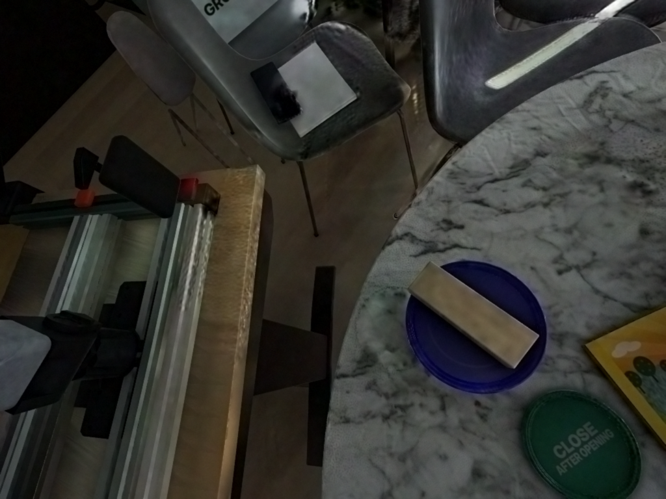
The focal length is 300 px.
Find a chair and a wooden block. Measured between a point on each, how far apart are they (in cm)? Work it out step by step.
Chair: at (150, 49), depth ≈ 94.6 cm
Wooden block: at (473, 307), depth ≈ 18.6 cm
Difference in the image plane ≈ 95.4 cm
Depth difference = 94.6 - 18.6 = 76.0 cm
Straight-line distance = √(difference in the image plane² + depth difference²) = √(95.4² + 76.0²) = 122.0 cm
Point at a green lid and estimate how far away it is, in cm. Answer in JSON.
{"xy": [596, 464], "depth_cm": 25.4}
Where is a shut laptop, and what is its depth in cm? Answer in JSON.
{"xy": [307, 85], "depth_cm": 88.2}
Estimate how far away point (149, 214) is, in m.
0.501
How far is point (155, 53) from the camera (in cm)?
96.1
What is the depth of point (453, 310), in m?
0.189
